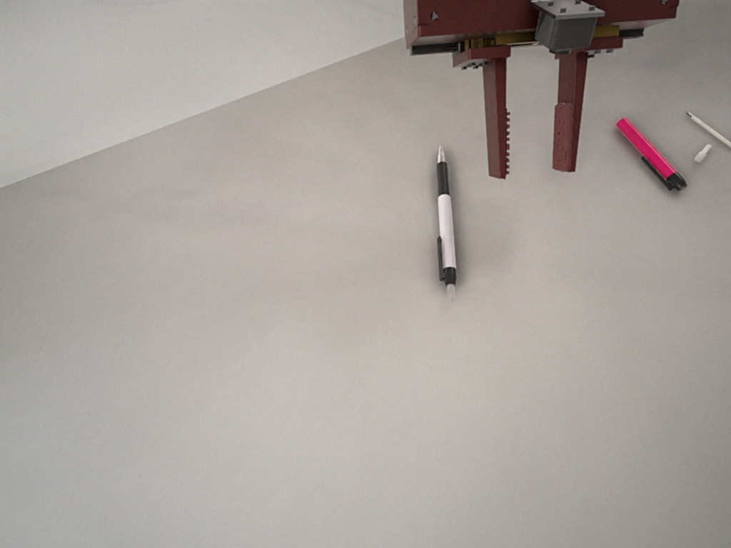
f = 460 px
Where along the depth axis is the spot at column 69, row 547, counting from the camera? 0.265 metres
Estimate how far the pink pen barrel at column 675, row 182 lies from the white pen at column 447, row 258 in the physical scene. 0.195 metres
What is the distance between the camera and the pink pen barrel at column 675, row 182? 0.360 metres
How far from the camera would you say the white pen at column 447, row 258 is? 0.334 metres
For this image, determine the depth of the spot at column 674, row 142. 0.390 metres
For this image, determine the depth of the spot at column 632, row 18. 0.278 metres
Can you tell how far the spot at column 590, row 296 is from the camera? 0.324 metres
